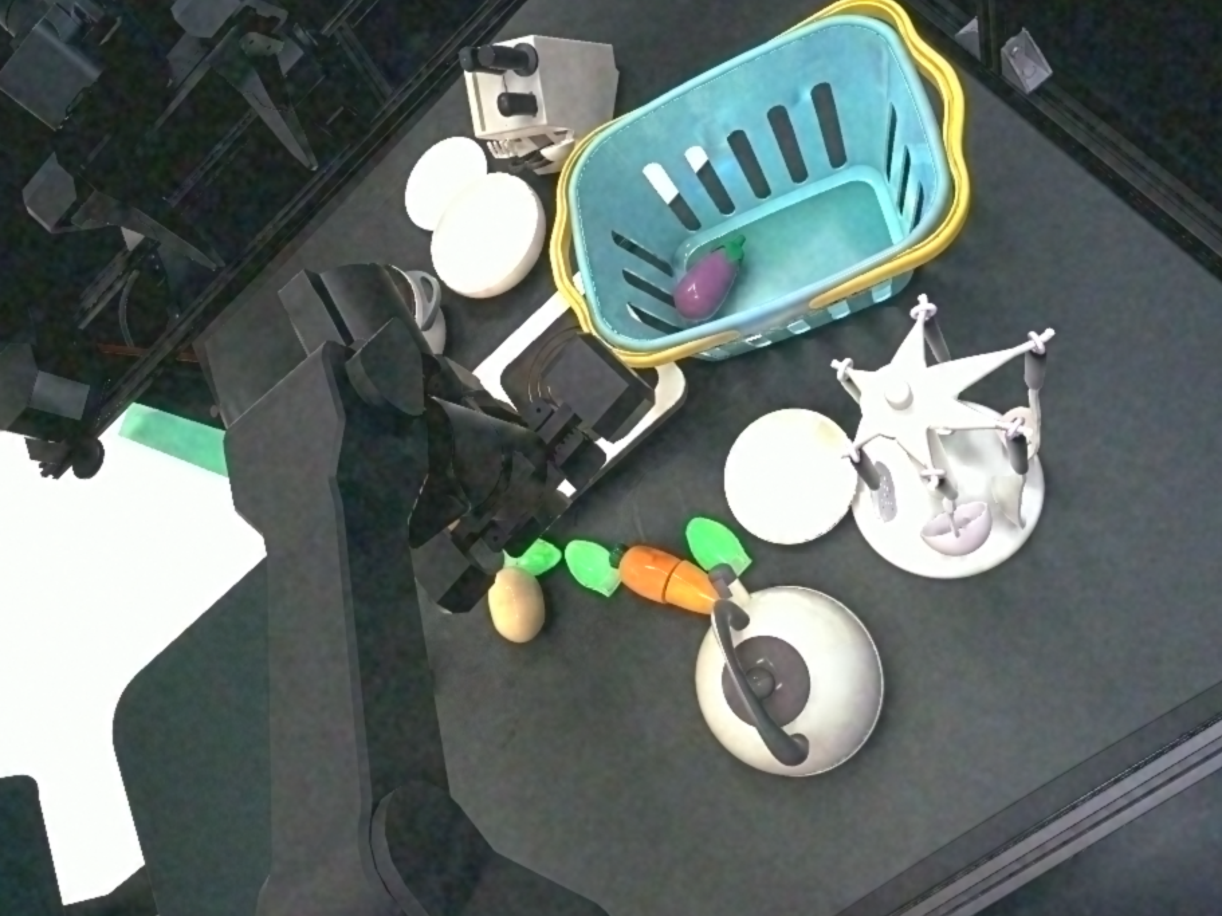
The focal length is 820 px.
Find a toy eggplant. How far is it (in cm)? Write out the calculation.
Pixel: (708, 286)
Edges: (680, 313), (742, 251)
Size in the image = √((742 - 680)² + (313 - 251)²) = 88 px
Physical size ≈ 6.8 cm
Distance = focal length · physical size / size in the image = 820 · 6.8 / 88 = 63.4 cm
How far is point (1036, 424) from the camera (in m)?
0.48
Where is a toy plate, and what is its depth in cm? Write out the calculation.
Pixel: (765, 472)
Edges: (772, 411), (805, 538)
Size in the image = √((805 - 772)² + (538 - 411)²) = 131 px
Physical size ≈ 9.8 cm
Distance = focal length · physical size / size in the image = 820 · 9.8 / 131 = 61.3 cm
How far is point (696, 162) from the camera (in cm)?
69.4
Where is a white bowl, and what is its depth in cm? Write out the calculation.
Pixel: (487, 209)
Edges: (443, 281), (533, 191)
Size in the image = √((533 - 443)² + (281 - 191)²) = 127 px
Physical size ≈ 11.7 cm
Distance = focal length · physical size / size in the image = 820 · 11.7 / 127 = 75.5 cm
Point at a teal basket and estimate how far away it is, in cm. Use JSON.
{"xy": [812, 248], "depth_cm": 63.4}
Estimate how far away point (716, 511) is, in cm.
62.7
